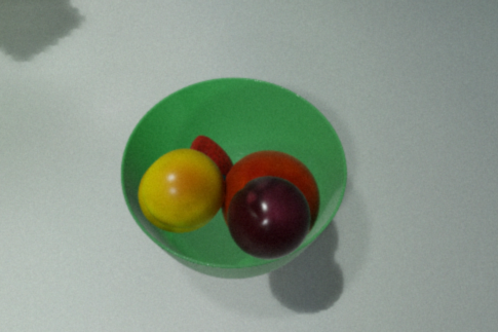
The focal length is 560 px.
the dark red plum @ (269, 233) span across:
2 in.
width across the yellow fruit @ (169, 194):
2 in.
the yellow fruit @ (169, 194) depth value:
14 in.
